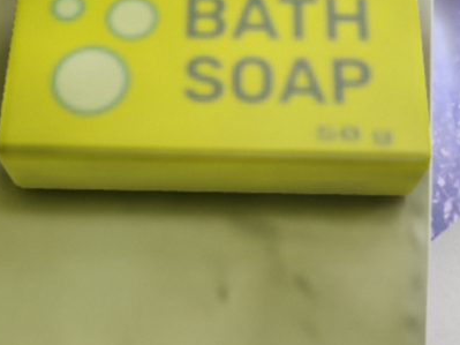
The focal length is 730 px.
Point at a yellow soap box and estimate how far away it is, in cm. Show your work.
Position in the image: (341, 50)
Endpoints: (5, 75), (425, 83)
Span in pixels = sqrt((425 - 5)^2 + (83 - 75)^2) = 420 px
Physical span: about 6.8 cm
Distance = focal length * physical span / span in pixels = 730 * 6.8 / 420 = 11.8 cm
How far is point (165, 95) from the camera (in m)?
0.117
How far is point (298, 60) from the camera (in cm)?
11.9
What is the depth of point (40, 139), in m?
0.114
